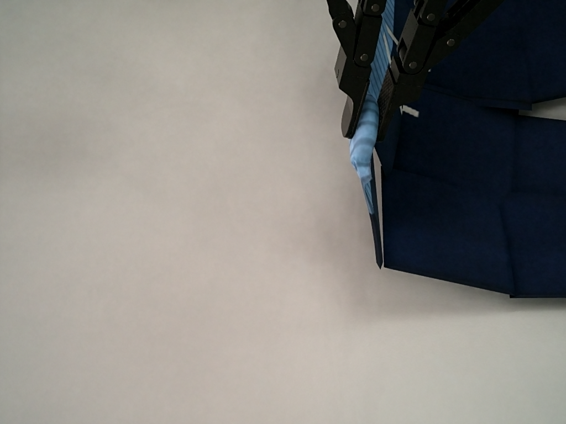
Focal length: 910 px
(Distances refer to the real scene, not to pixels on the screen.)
The distance of the spot at (466, 25) from the spot at (519, 38) is about 23.3 cm.
The spot at (359, 375) appears at a camera distance of 57.4 cm.
Of the spot at (551, 306) and the spot at (519, 38), the more distant from the viewpoint is the spot at (519, 38).
